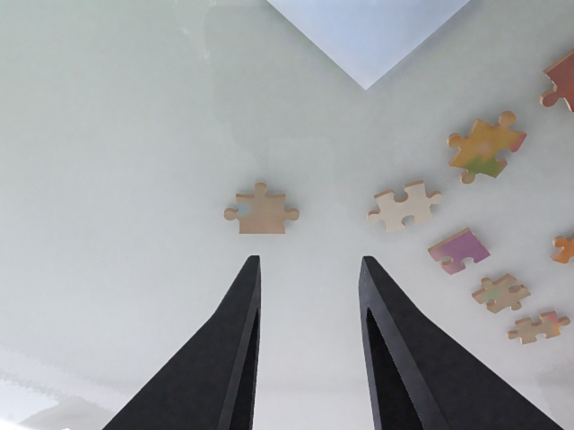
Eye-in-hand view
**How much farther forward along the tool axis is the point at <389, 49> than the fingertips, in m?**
0.028 meters

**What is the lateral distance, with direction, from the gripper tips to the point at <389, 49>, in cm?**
2.1 centimeters to the right

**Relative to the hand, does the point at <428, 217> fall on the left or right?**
right

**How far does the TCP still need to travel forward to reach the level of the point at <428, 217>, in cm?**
2.9 centimeters

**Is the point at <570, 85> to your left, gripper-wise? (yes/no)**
no

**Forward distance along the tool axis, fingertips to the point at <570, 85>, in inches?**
1.1 inches

